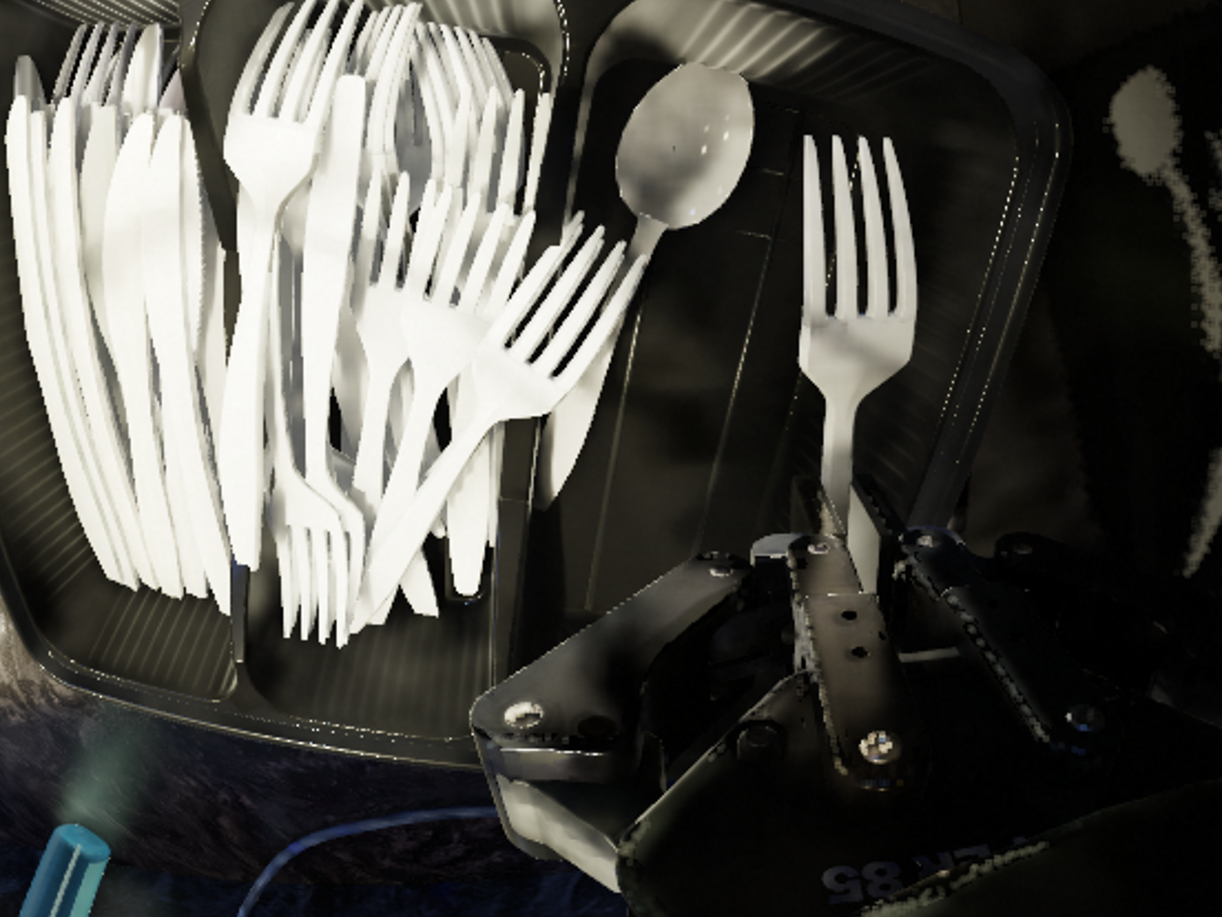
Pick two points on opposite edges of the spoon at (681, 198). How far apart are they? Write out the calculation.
True span ≈ 3.1 cm
Endpoints: (617, 188), (721, 205)
Span in pixels = sqrt((721 - 617)^2 + (205 - 188)^2) = 105 px
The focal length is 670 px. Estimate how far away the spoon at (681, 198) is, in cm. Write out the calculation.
Distance from the camera = focal length * true span / span in pixels = 670 * 3.1 / 105 = 19.8 cm
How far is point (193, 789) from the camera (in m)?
0.28
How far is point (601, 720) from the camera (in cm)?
8.0
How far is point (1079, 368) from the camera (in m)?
0.16
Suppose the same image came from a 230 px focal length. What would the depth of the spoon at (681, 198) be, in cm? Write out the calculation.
Distance from the camera = focal length * true span / span in pixels = 230 * 3.1 / 105 = 6.8 cm
